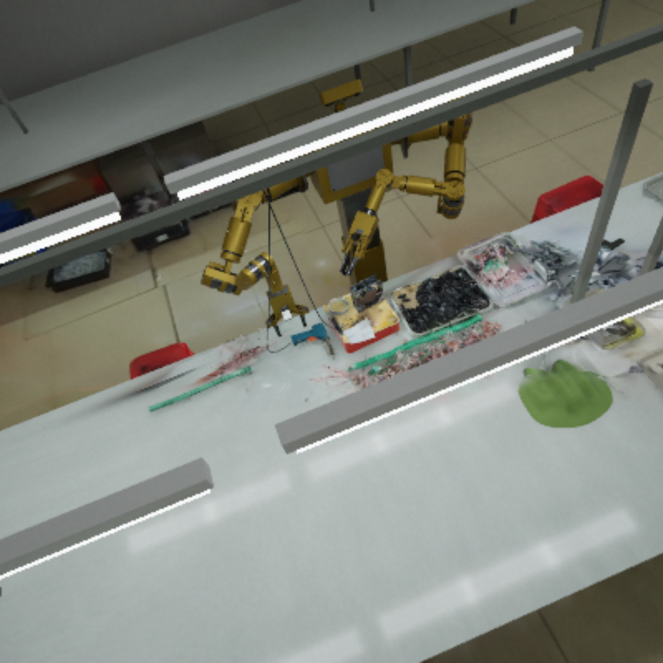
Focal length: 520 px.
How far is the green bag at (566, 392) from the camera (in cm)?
178.3
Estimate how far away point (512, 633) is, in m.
2.015
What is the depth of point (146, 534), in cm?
173.5
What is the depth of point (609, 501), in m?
1.539
